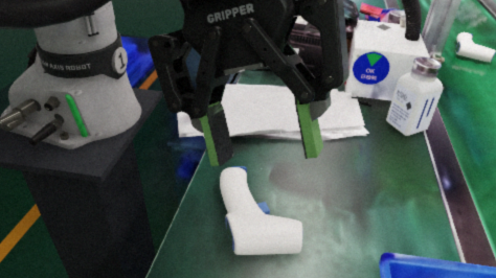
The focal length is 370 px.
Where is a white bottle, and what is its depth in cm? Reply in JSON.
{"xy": [408, 100], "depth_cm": 60.6}
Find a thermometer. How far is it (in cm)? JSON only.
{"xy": [239, 201], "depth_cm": 46.5}
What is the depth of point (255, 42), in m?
0.242
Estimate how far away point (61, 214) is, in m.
0.687
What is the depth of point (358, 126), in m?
0.638
